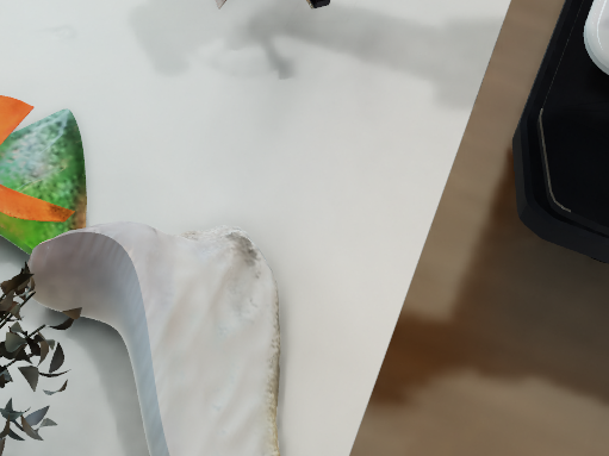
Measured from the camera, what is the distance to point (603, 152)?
2.349 metres

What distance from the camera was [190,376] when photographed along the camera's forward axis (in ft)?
4.897

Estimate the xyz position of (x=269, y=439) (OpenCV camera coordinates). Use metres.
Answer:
(-0.032, 0.193, 1.533)

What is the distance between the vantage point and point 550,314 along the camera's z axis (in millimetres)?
2407

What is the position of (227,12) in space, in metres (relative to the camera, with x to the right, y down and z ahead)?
(-0.077, -0.216, 1.707)

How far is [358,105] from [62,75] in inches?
11.49

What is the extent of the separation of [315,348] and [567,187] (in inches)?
32.80

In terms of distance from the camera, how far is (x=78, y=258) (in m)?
1.496

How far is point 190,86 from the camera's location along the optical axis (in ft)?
5.499

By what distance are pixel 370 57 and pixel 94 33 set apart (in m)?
0.274

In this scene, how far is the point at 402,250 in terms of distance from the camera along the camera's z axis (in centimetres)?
163.1

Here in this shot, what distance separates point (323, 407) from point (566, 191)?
85.6 cm

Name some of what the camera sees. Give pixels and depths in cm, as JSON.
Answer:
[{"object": "white curved slab", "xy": [207, 351], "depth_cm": 151.2}]

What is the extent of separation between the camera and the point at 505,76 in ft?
8.307

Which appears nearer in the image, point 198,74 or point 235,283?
point 235,283

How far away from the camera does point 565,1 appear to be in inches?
97.36
